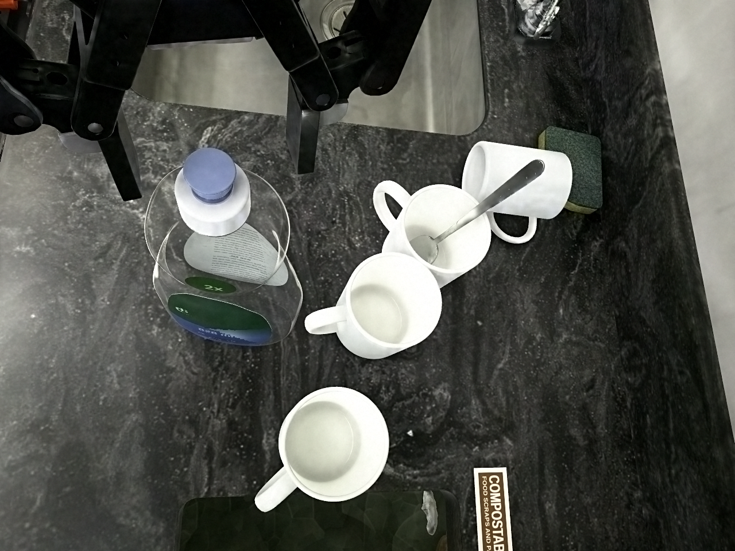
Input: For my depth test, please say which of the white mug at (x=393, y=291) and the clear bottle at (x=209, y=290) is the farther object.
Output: Farther: the white mug
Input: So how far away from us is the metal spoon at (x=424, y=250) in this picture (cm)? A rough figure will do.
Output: It's roughly 49 cm from the lens.
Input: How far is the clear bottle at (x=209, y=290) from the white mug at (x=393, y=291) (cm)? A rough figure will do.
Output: Approximately 25 cm.
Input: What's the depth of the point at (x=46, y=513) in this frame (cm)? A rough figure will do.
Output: Maybe 40 cm.
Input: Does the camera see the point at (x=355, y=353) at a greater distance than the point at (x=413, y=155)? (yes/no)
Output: No
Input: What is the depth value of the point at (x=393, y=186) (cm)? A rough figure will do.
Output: It's 45 cm away.
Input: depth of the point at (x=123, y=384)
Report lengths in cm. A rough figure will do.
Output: That's 43 cm.
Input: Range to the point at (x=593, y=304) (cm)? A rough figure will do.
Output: The depth is 55 cm.
